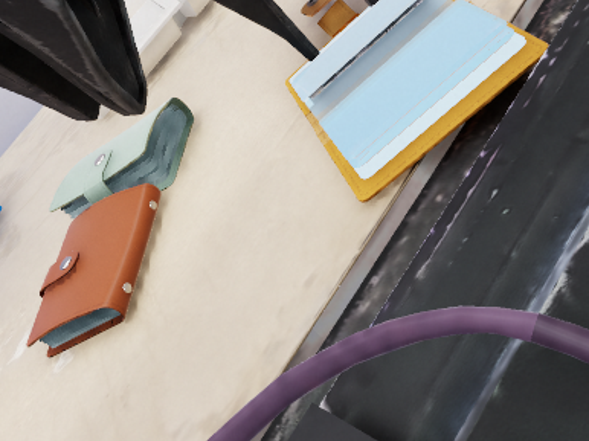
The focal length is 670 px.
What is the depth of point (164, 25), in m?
0.608
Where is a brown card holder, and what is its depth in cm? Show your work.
Location: (110, 235)
Edge pixels: (68, 349), (117, 192)
Size in pixels = √((117 − 68)² + (349 − 192)²) = 164 px
Real size ≈ 11.0 cm
Depth = focal length × real size ÷ size in pixels = 670 × 11.0 ÷ 164 = 44.9 cm
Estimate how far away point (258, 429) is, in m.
0.129
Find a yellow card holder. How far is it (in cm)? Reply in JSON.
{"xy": [444, 92], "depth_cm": 30.2}
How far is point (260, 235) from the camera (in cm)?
34.5
